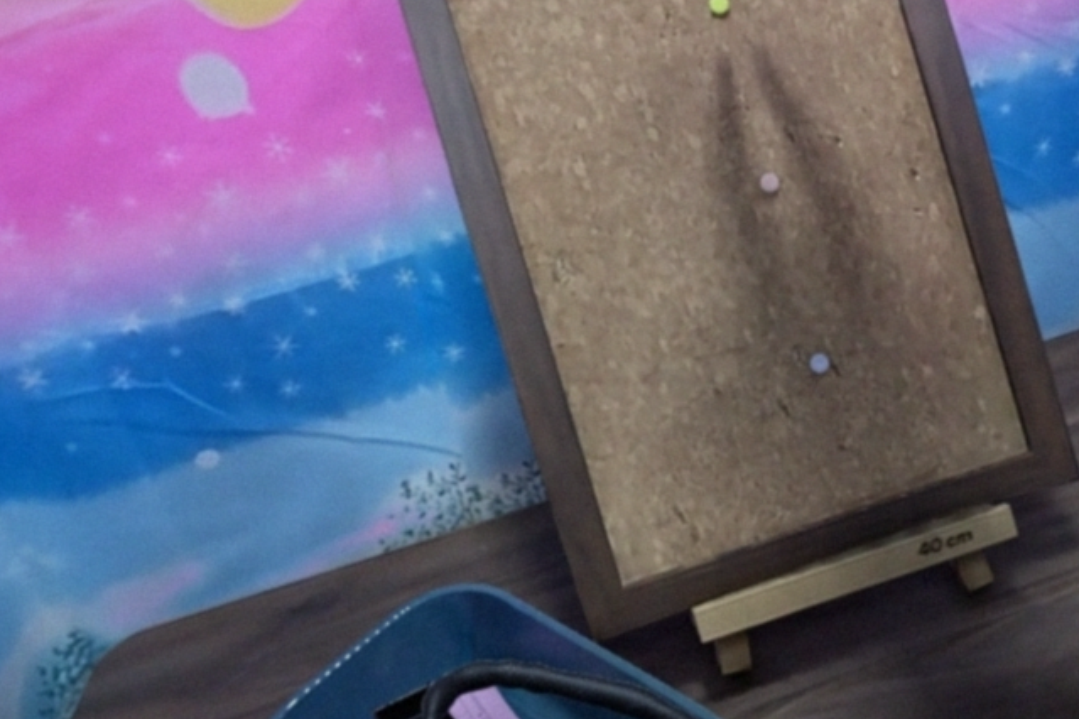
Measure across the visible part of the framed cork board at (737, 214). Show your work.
Actual size ≈ 30.3 cm
Opposite edges: (485, 290), (987, 141)
Apparent size = sqrt((987 - 485)^2 + (290 - 141)^2) = 524 px
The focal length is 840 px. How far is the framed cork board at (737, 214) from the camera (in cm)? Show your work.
Distance from the camera = focal length * actual size / apparent size = 840 * 30.3 / 524 = 48.6 cm
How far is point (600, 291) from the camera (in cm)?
46.8
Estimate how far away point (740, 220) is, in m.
0.477
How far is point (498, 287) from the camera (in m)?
0.459
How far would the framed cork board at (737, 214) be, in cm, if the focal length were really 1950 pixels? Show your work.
Distance from the camera = focal length * actual size / apparent size = 1950 * 30.3 / 524 = 112.8 cm
